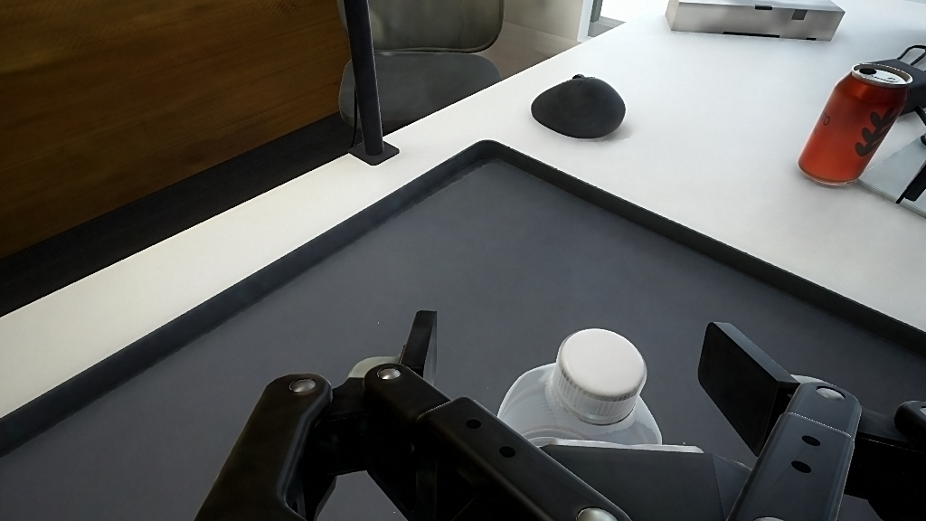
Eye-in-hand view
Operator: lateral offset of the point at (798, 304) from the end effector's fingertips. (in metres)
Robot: 0.258 metres to the right.
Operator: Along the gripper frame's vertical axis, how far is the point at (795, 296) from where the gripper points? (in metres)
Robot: 0.094 metres down.
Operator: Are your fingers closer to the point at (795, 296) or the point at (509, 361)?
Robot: The point at (509, 361).
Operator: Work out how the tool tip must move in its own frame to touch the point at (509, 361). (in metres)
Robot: 0.004 metres to the left, 0.123 metres down, 0.186 metres forward.
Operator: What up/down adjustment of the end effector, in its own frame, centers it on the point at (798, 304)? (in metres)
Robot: 0.099 metres down.
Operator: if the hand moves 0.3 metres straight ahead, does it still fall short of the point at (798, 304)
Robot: No.
